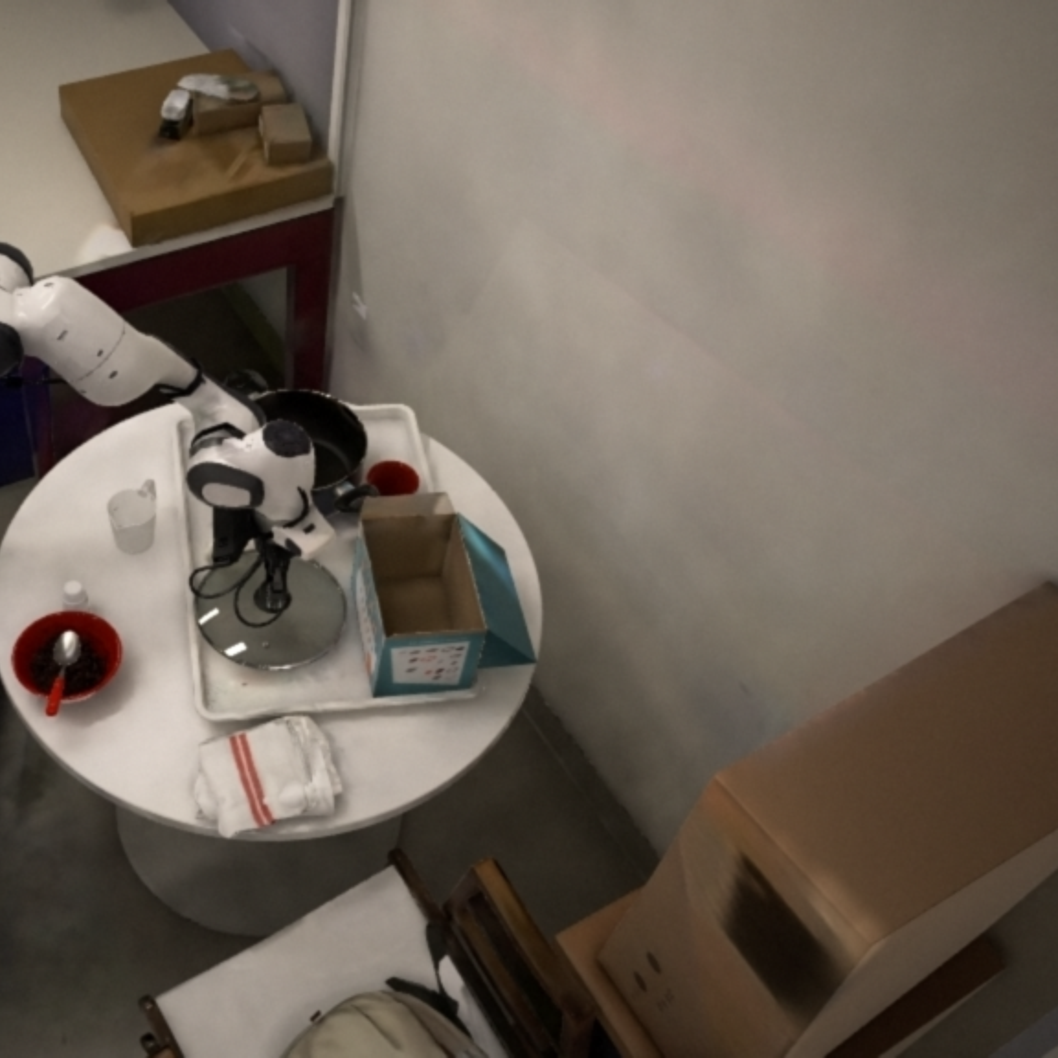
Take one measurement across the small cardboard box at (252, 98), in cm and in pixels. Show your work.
Actual size ≈ 21.0 cm
Edge pixels: (195, 109), (285, 93)
Apparent size = √((285 - 195)² + (109 - 93)²) = 91 px
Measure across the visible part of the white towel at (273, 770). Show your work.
Actual size ≈ 18.4 cm
Edge pixels: (211, 790), (330, 752)
Apparent size = √((330 - 211)² + (790 - 752)²) = 125 px
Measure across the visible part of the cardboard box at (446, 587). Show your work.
Actual size ≈ 26.0 cm
Edge pixels: (354, 605), (512, 576)
Apparent size = √((512 - 354)² + (605 - 576)²) = 161 px
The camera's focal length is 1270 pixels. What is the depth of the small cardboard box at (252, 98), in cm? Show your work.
Depth = focal length · actual size / apparent size = 1270 · 21.0 / 91 = 293.1 cm
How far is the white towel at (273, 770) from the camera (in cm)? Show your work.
Depth = focal length · actual size / apparent size = 1270 · 18.4 / 125 = 186.9 cm
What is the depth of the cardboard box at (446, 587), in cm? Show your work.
Depth = focal length · actual size / apparent size = 1270 · 26.0 / 161 = 205.1 cm
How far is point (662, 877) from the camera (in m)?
1.479
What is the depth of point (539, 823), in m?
2.707
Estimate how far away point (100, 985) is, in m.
2.411
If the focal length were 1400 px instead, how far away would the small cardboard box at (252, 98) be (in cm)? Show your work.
Depth = focal length · actual size / apparent size = 1400 · 21.0 / 91 = 323.1 cm
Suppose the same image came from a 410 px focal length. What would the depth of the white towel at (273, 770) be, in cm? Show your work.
Depth = focal length · actual size / apparent size = 410 · 18.4 / 125 = 60.4 cm
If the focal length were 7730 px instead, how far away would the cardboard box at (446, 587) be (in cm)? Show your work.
Depth = focal length · actual size / apparent size = 7730 · 26.0 / 161 = 1248.3 cm
